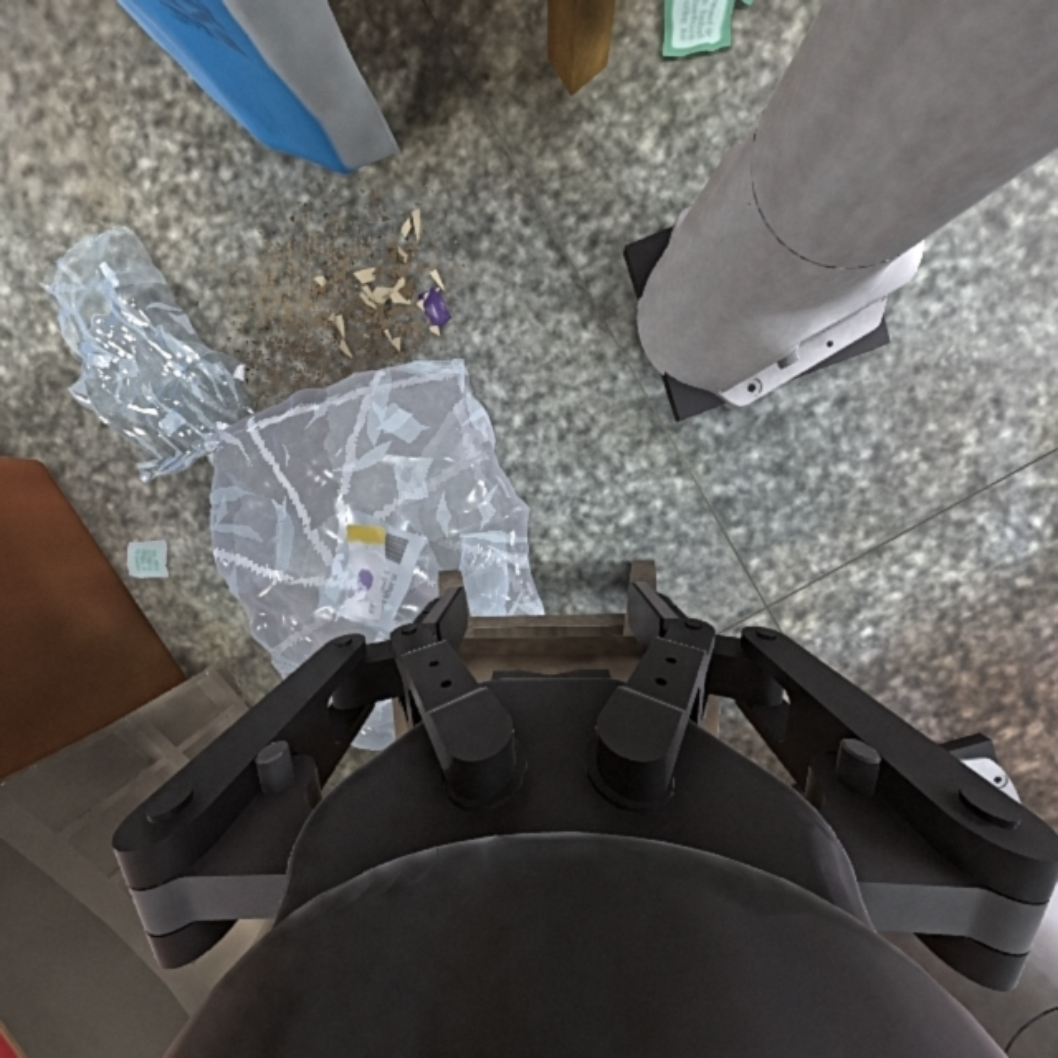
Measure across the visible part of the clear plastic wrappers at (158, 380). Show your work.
Physical size ≈ 23.6 cm
Endpoints: (59, 258), (216, 451)
Apparent size = √((216 − 59)² + (451 − 258)²) = 249 px
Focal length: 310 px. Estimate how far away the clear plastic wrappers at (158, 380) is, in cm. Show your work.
Depth = focal length × physical size / apparent size = 310 × 23.6 / 249 = 29.4 cm
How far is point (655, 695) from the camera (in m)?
0.064
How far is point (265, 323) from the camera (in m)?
0.322
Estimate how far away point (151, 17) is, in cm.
22.7
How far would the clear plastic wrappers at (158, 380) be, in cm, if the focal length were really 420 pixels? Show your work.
Depth = focal length × physical size / apparent size = 420 × 23.6 / 249 = 39.8 cm
